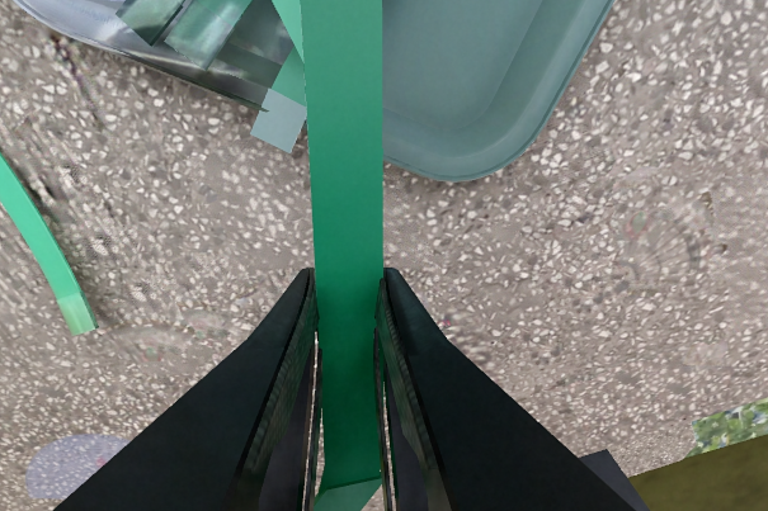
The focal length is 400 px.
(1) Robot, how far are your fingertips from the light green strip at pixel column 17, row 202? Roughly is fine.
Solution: Approximately 17 cm
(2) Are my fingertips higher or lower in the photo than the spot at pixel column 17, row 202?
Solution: Lower
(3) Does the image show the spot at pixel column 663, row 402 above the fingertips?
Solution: No
